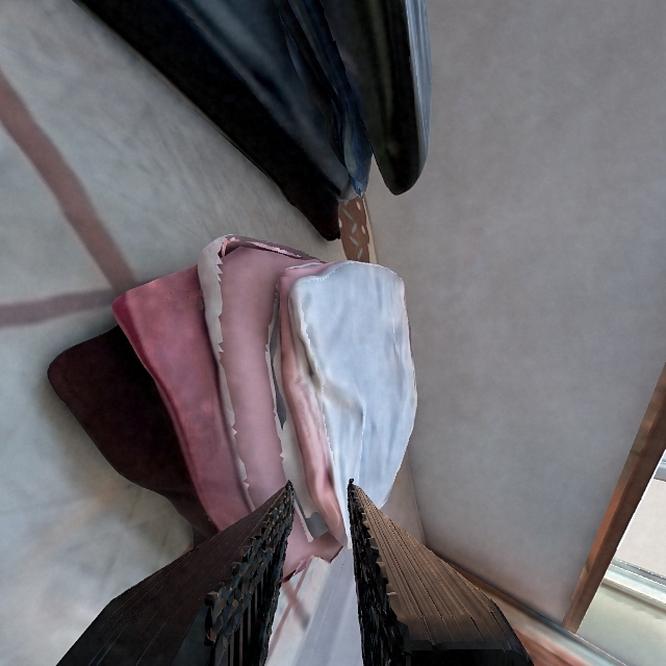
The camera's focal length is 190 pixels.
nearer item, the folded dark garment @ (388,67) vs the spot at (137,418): the spot at (137,418)
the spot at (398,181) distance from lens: 170 millimeters
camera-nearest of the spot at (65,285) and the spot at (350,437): the spot at (65,285)
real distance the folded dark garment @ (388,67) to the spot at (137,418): 235 millimeters
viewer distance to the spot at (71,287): 93 millimeters
